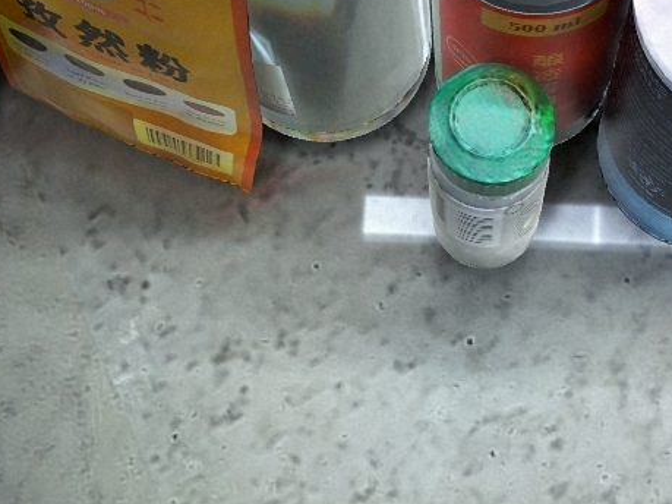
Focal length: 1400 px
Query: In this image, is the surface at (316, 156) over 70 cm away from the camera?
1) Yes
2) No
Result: 2
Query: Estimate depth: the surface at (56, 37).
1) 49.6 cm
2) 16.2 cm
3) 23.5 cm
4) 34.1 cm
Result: 1
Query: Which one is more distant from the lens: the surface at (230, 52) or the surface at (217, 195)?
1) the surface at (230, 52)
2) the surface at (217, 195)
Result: 2
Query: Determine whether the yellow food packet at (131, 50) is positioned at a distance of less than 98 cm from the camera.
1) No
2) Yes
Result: 2
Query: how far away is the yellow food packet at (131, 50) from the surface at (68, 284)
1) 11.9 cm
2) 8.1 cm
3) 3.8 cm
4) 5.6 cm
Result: 1
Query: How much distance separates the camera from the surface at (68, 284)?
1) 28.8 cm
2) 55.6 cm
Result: 2
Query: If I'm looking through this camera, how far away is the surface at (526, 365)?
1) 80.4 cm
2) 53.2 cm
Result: 2
